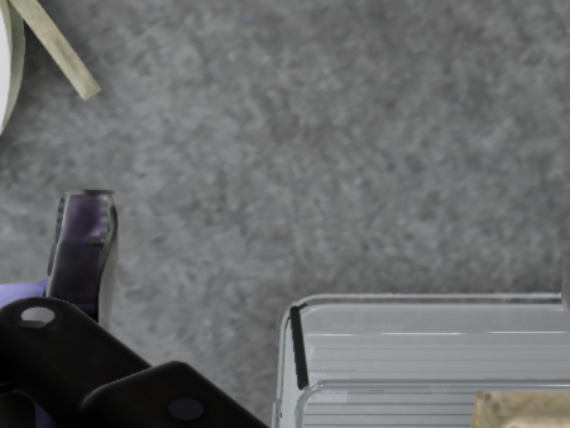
1. I want the one farther from the camera, the spot at pixel (60, 248) or the spot at pixel (507, 94). Answer in a sentence.
Between the spot at pixel (60, 248) and the spot at pixel (507, 94), the greater distance from the camera belongs to the spot at pixel (507, 94).
2. Order the spot at pixel (262, 374) and the spot at pixel (221, 70) by distance to the camera: which is closest? Answer in a sentence.
Depth-wise, of the spot at pixel (262, 374) and the spot at pixel (221, 70), the nearer is the spot at pixel (221, 70).
3. Guess how far the spot at pixel (384, 110) is from the lens. Answer in a sentence.
The spot at pixel (384, 110) appears at a camera distance of 21.5 cm.
4. I'd like the distance from the camera to the spot at pixel (291, 44). Answer in a sentence.
The depth of the spot at pixel (291, 44) is 20.6 cm.
